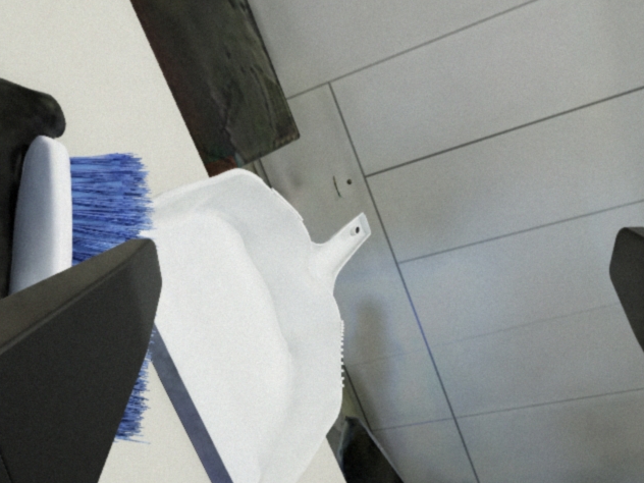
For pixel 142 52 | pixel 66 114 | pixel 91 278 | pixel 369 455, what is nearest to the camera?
pixel 91 278

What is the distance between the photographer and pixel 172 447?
403 millimetres

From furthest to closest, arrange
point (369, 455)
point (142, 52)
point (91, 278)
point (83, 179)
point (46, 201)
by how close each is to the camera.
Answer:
point (369, 455)
point (142, 52)
point (83, 179)
point (46, 201)
point (91, 278)

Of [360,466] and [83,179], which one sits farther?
[360,466]

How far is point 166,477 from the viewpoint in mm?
391

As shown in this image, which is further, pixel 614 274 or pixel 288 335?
pixel 288 335

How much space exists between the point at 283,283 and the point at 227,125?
0.864 metres

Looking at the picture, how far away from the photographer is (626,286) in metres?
0.105

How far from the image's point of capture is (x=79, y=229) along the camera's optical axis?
1.045 ft

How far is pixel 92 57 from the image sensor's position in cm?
43.4

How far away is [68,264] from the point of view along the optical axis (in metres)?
0.304

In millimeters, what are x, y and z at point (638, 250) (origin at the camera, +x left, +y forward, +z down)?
(-55, 101, 2)

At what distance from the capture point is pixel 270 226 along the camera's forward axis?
0.550 meters

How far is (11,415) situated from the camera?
0.224 feet

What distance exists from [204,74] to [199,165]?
0.871m

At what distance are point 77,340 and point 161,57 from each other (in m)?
1.207

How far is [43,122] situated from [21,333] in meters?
0.314

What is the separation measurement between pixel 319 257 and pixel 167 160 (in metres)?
0.180

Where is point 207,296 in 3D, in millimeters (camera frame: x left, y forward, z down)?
(93, 481, 44)

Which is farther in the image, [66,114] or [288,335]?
[288,335]

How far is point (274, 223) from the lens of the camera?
549 millimetres

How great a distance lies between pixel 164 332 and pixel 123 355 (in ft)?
1.079

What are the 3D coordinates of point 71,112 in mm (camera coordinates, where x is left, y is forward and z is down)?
(168, 400, -86)
